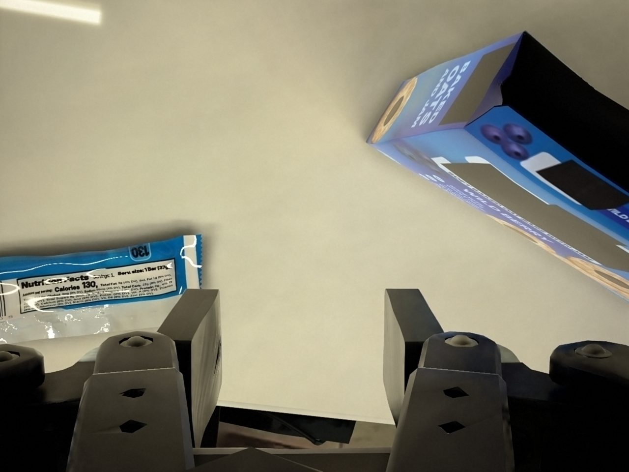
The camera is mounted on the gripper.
(1) Of the blue snack box at (528, 132) and pixel (377, 162), which one is farther from the camera?
Solution: pixel (377, 162)
(2) From where the camera sits, does pixel (204, 341) lie nearer than pixel (74, 321)? Return a boolean.
Solution: True
(3) How much distance separates the camera from pixel (108, 54), in mm?
Solution: 362
(4) What's the range from the camera to pixel (557, 116), in mm?
Solution: 287
(5) Please compute the straight-line distance between the blue snack box at (528, 132) and pixel (377, 162). Answer in mm.
Solution: 171
(6) Pixel (538, 304) — depth, in mm?
Solution: 409
(7) distance camera pixel (377, 141)
Answer in mm.
Solution: 352
